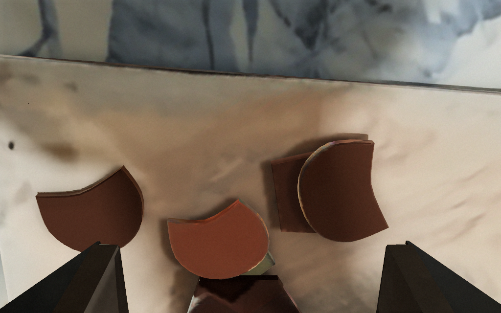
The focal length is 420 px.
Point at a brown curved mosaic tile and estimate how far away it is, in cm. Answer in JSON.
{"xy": [85, 209], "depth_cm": 18.7}
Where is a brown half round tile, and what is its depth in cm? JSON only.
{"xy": [321, 180], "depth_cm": 17.8}
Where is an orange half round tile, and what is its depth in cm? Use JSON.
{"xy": [216, 243], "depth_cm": 19.1}
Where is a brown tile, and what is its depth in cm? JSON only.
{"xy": [291, 205], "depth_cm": 18.7}
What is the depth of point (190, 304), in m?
0.204
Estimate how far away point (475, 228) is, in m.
0.197
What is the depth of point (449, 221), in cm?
19.6
